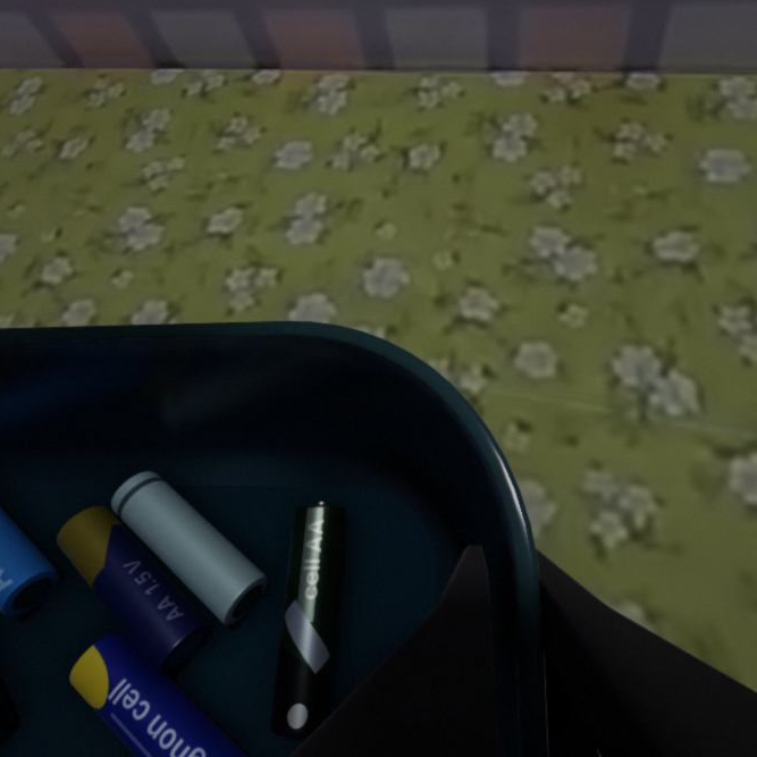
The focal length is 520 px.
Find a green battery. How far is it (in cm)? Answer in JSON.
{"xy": [302, 606], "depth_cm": 12.6}
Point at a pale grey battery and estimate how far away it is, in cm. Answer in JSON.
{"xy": [185, 533], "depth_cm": 13.8}
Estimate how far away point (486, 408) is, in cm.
20.6
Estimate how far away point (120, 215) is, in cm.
28.8
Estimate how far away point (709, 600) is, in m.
0.17
